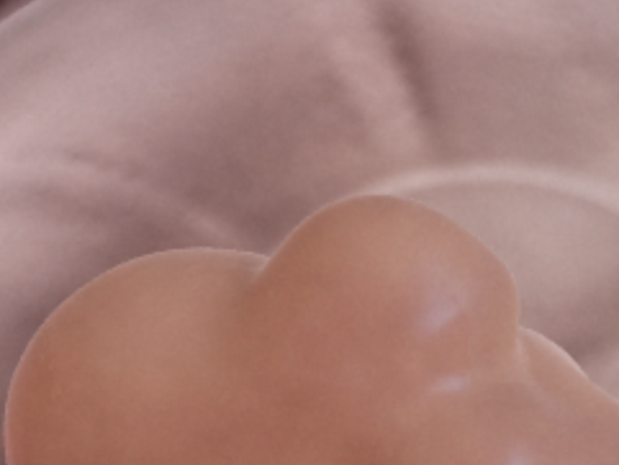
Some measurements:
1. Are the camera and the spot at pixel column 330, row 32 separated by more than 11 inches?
No
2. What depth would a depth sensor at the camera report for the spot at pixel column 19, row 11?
The spot at pixel column 19, row 11 is at a depth of 3.9 inches.
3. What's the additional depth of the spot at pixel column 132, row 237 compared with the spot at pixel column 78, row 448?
The spot at pixel column 132, row 237 is more remote from the camera than the spot at pixel column 78, row 448 by 1.6 inches.
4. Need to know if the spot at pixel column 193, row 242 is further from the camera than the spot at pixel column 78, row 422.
Yes
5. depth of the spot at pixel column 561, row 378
Looking through the camera, the spot at pixel column 561, row 378 is about 3.6 inches away.
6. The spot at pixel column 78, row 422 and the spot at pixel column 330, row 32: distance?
Between the spot at pixel column 78, row 422 and the spot at pixel column 330, row 32, the distance is 1.6 inches.
